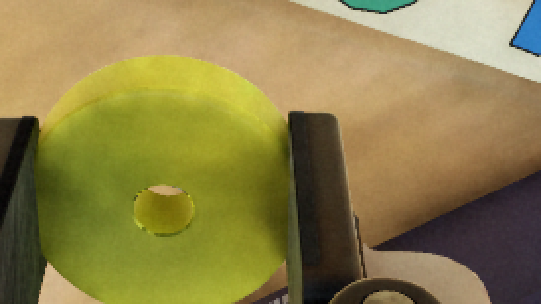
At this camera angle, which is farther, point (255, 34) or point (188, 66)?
point (255, 34)

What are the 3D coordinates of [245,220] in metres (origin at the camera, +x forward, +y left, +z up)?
(0.144, 0.003, -0.009)

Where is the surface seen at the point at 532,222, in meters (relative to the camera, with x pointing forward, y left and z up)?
(0.241, -0.055, -0.015)

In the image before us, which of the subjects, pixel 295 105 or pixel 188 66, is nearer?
pixel 188 66

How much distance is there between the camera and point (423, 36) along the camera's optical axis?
8.74 inches

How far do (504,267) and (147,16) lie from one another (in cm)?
9.0

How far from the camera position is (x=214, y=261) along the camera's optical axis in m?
0.148

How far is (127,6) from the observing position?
22.9cm

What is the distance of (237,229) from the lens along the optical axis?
0.475 feet

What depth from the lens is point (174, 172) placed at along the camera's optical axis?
0.460ft

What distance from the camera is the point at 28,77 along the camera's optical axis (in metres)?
0.237

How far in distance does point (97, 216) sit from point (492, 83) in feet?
0.402

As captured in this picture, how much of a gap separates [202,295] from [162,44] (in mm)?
94

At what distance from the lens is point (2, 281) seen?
0.122m

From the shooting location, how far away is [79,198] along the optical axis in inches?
5.59

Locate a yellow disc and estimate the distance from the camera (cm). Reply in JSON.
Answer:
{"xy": [93, 224], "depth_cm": 14.4}

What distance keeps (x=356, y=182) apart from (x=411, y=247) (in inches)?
0.76
